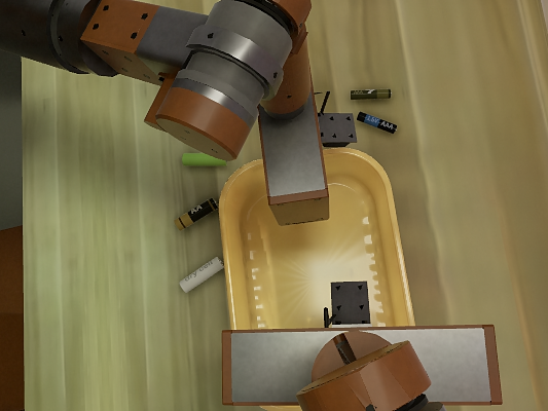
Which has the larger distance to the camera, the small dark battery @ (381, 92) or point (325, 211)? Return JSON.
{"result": "small dark battery @ (381, 92)"}
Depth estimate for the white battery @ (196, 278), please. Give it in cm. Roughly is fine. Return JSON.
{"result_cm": 61}
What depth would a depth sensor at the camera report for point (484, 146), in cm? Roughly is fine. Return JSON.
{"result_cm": 62}
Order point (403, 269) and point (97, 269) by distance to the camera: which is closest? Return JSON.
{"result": "point (403, 269)"}
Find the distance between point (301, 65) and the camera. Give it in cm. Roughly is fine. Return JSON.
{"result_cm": 35}
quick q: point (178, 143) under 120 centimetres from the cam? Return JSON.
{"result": true}
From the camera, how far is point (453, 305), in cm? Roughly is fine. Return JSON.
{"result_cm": 59}
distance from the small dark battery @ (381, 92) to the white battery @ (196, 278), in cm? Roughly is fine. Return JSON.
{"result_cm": 29}
